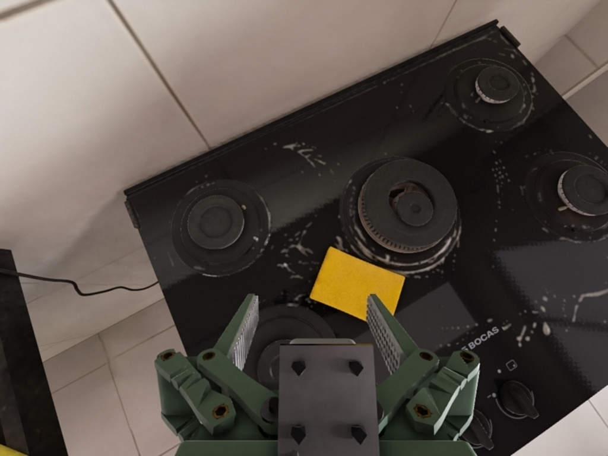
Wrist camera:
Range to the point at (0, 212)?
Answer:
The point at (0, 212) sits about 333 millimetres away.
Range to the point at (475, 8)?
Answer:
The point at (475, 8) sits about 451 millimetres away.
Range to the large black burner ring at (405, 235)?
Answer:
The large black burner ring at (405, 235) sits about 358 millimetres away.
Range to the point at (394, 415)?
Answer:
The point at (394, 415) sits about 94 millimetres away.
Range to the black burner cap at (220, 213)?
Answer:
The black burner cap at (220, 213) sits about 372 millimetres away.
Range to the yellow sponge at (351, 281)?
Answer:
The yellow sponge at (351, 281) sits about 355 millimetres away.
